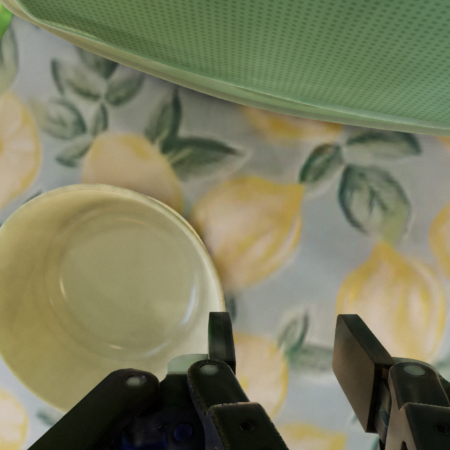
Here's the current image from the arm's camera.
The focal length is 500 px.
Centering the tool tip on the surface at (137,295) calls for a sideways translation of 7.1 cm to the left.
The z-distance from the camera to the surface at (137,295) is 34.3 cm.
